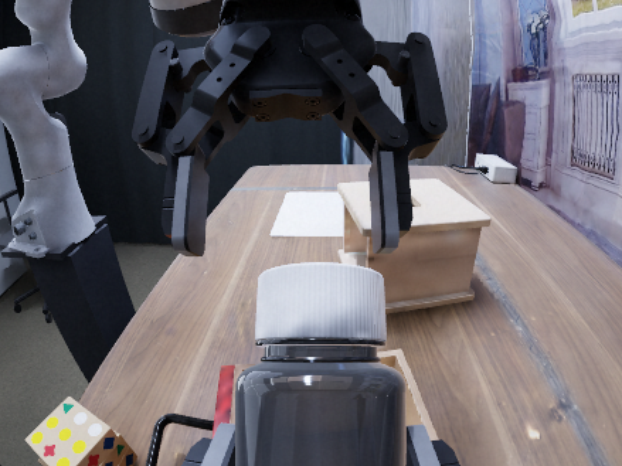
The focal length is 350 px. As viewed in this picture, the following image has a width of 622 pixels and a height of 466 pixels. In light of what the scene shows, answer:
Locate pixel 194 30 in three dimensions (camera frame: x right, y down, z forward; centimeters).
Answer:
(-10.6, -18.0, 26.6)

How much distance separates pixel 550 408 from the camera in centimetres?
23.9

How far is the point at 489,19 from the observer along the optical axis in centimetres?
83.4

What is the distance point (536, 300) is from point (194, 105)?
444mm

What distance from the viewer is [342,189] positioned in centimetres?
44.8

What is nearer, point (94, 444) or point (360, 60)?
point (360, 60)

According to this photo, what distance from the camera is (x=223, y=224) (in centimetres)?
63.7

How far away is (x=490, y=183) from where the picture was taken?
823 mm

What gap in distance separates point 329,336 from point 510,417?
0.272 m

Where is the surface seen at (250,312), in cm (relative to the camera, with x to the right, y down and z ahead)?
(-7.2, 9.3, 40.3)

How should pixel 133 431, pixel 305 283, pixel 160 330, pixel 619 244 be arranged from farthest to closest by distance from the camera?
pixel 619 244 > pixel 160 330 > pixel 133 431 > pixel 305 283

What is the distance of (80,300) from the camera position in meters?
0.590

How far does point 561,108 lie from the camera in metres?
0.577

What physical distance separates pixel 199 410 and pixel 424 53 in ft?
1.032

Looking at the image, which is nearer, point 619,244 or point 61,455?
point 61,455

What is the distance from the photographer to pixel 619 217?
0.428 meters

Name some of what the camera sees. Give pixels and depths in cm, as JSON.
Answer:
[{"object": "white box", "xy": [496, 169], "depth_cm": 80.1}, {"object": "white paper", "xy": [325, 221], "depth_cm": 62.7}, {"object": "wooden puzzle cube", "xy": [70, 431], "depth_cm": 18.2}]

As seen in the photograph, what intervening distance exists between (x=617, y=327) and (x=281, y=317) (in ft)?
1.519
